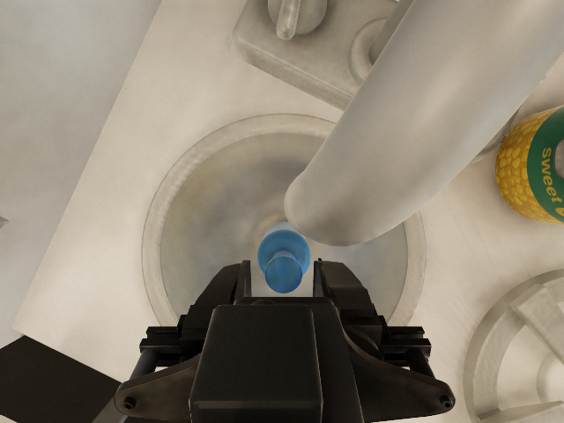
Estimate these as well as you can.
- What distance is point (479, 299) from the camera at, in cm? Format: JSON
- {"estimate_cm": 21}
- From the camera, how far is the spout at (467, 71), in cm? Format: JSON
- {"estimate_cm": 4}
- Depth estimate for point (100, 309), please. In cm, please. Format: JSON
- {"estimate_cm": 21}
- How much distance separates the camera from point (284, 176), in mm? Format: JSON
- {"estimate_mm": 245}
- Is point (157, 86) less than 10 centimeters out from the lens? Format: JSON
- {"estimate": false}
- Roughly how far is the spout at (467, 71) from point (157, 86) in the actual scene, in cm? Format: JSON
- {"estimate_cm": 19}
